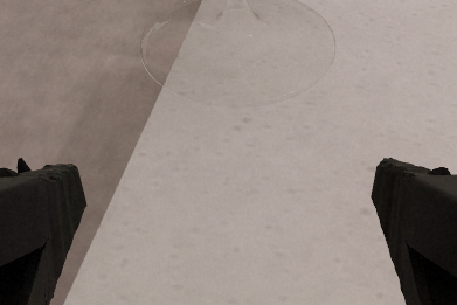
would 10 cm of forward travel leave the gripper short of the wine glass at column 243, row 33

yes

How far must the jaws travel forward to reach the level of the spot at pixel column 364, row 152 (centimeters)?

About 8 cm, forward only.

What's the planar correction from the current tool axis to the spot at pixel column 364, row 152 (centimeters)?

Move 4 cm to the right and 4 cm down.

